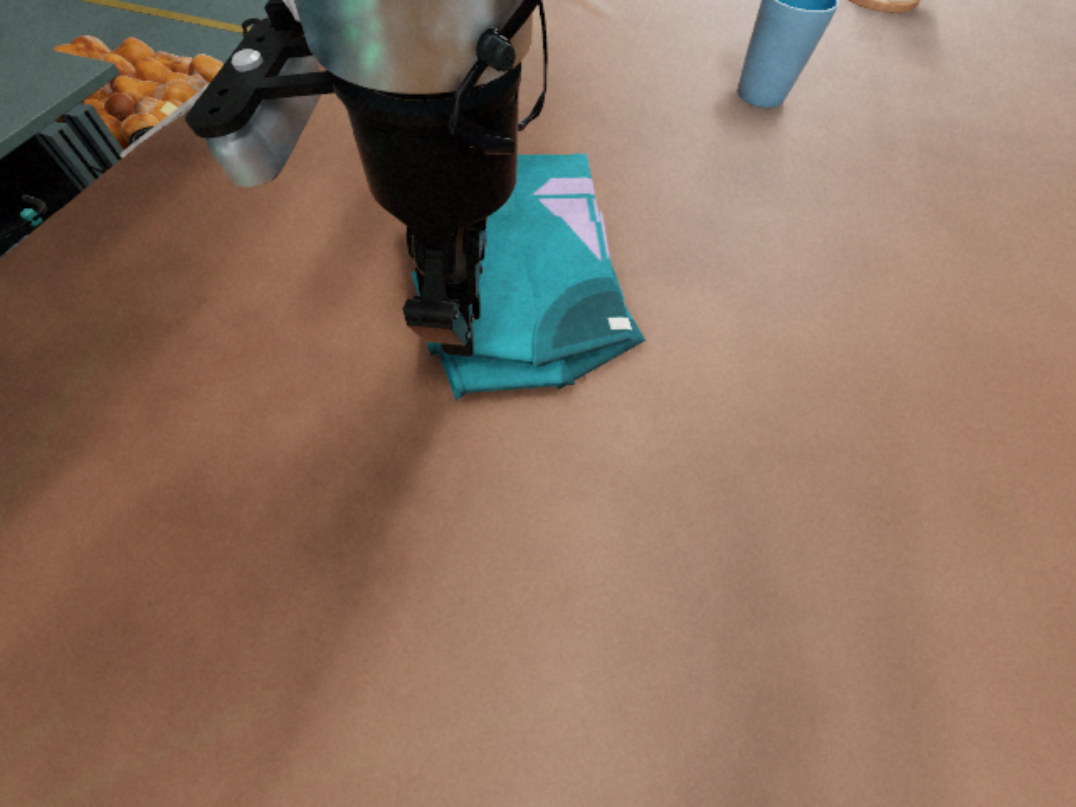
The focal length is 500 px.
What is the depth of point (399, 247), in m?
0.450
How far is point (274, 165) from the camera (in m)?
0.216
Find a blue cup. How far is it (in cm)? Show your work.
Pixel: (789, 49)
Edges: (750, 40), (810, 57)
Apparent span = sqrt((810 - 750)**2 + (57 - 40)**2) = 62 px
Physical span ~ 7.0 cm
Depth = focal length * physical span / apparent span = 500 * 7.0 / 62 = 56.5 cm
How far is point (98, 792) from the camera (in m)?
0.244
